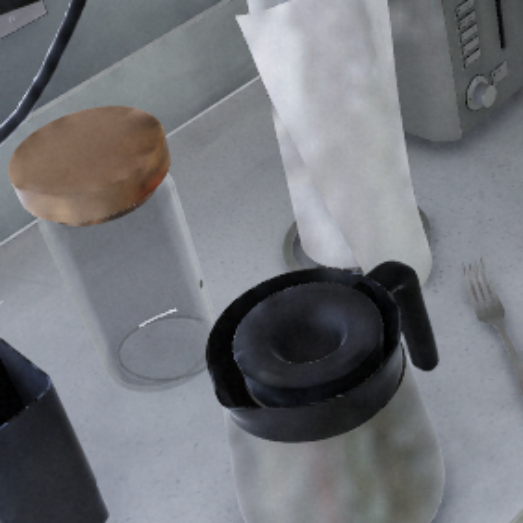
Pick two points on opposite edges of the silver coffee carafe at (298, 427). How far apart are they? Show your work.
Real size ≈ 13.4 cm
Endpoints: (228, 443), (422, 399)
Size in the image = √((422 - 228)² + (443 - 399)²) = 199 px
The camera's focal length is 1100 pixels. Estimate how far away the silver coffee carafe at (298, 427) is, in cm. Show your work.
Distance = focal length · real size / size in the image = 1100 · 13.4 / 199 = 74.1 cm
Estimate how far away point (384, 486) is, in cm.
73.8
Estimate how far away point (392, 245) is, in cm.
95.8
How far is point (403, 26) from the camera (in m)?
1.07
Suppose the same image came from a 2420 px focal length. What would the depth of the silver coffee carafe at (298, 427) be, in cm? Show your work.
Distance = focal length · real size / size in the image = 2420 · 13.4 / 199 = 163.0 cm
